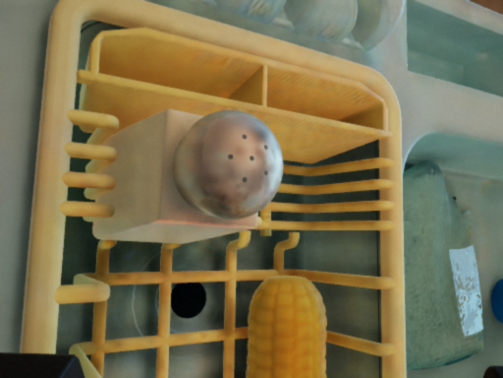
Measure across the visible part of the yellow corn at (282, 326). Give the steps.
Physical size ≈ 3.1 cm
Endpoints: (247, 326), (325, 326)
Size in pixels = 325 - 247 = 78 px
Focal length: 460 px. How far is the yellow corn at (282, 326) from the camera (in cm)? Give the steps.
Depth = focal length × physical size / size in pixels = 460 × 3.1 / 78 = 18.3 cm
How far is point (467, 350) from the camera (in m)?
0.28
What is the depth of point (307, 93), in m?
0.17
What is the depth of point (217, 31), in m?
0.14
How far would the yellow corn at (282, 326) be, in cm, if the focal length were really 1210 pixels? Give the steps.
Depth = focal length × physical size / size in pixels = 1210 × 3.1 / 78 = 48.1 cm
